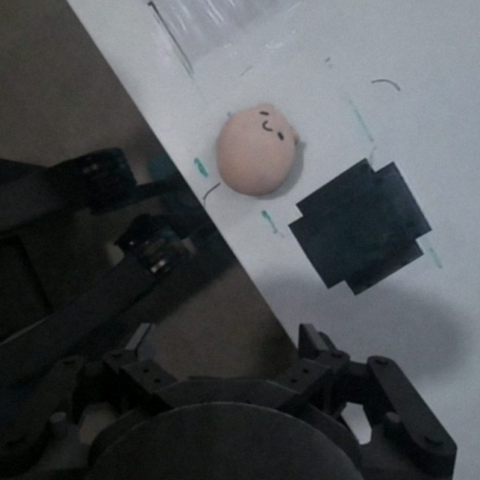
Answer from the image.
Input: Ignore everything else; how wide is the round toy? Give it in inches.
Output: 3.3 inches
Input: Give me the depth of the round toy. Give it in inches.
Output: 13.2 inches
